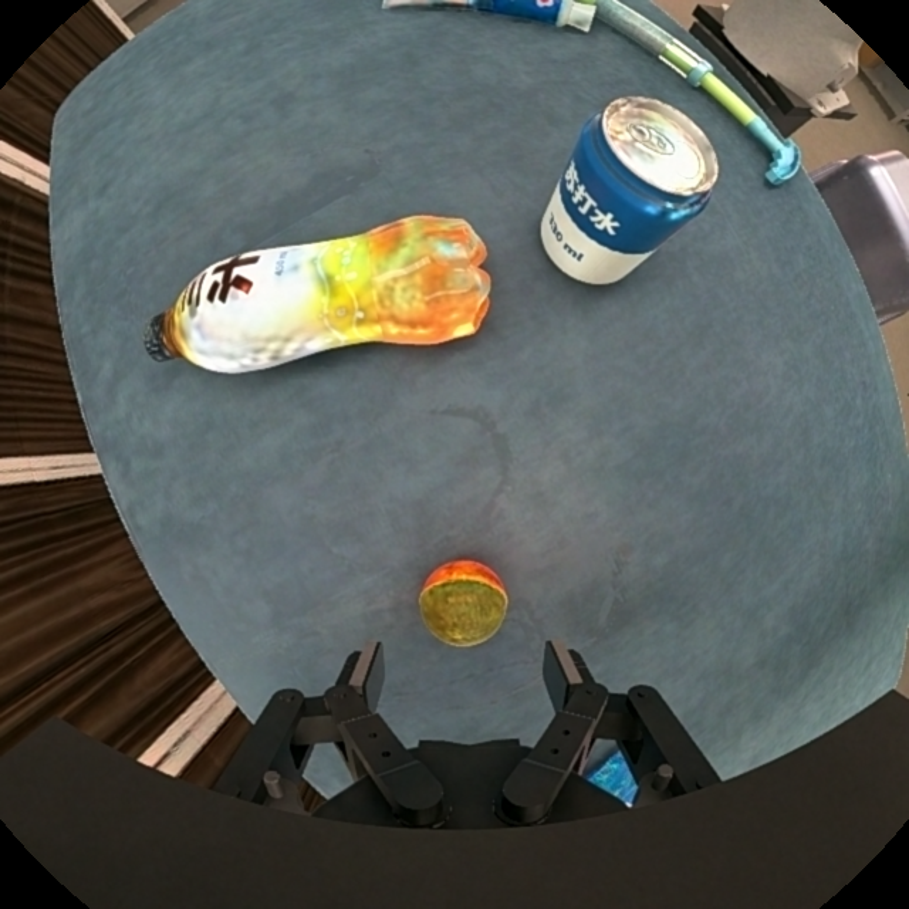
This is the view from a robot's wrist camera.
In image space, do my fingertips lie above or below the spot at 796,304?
In the 2D image, the fingertips are below the spot at 796,304.
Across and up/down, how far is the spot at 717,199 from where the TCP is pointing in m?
Shift it 0.199 meters to the right and 0.285 meters up.
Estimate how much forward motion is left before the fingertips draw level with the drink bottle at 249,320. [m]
It's 0.012 meters.
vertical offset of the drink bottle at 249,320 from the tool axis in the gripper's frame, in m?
The up/down offset of the drink bottle at 249,320 from the tool axis, in the tool frame, is 0.157 meters up.
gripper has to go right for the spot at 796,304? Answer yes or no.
Yes.
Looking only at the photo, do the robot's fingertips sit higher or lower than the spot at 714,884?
The robot's fingertips are higher in the photo.
